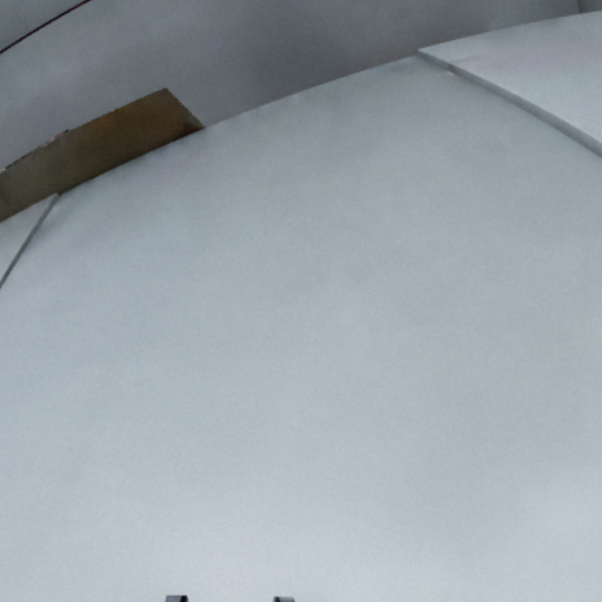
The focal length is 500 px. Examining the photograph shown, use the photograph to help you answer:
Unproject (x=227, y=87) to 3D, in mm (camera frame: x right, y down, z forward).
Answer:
(-159, -499, 1096)

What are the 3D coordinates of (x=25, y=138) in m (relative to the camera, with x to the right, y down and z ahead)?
(-0.673, -0.420, 1.080)

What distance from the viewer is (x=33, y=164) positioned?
0.706m

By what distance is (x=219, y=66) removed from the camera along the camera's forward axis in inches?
41.90

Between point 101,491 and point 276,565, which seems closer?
point 276,565

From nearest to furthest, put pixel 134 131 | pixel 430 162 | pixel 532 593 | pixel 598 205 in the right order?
pixel 532 593
pixel 598 205
pixel 430 162
pixel 134 131

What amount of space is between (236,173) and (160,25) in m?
0.716

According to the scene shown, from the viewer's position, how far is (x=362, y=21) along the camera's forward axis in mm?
1039

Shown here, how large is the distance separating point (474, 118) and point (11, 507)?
489 mm

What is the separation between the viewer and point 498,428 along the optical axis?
19.7cm

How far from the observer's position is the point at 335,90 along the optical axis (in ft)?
2.144

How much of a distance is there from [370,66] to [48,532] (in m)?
1.154

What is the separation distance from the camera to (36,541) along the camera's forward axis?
0.217 meters

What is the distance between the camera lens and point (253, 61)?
3.503ft

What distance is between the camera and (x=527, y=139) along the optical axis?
1.252 ft

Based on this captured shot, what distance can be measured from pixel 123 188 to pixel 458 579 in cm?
60.5

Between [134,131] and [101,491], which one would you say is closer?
[101,491]

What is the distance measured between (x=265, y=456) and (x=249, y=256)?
7.15 inches

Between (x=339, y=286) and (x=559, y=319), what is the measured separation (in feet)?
0.436

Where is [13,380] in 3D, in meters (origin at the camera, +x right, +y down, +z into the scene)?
(-0.226, 0.062, 0.349)

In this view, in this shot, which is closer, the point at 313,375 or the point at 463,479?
the point at 463,479

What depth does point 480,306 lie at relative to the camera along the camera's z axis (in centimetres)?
25.6

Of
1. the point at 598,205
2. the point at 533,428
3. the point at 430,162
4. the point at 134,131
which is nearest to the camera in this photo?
the point at 533,428
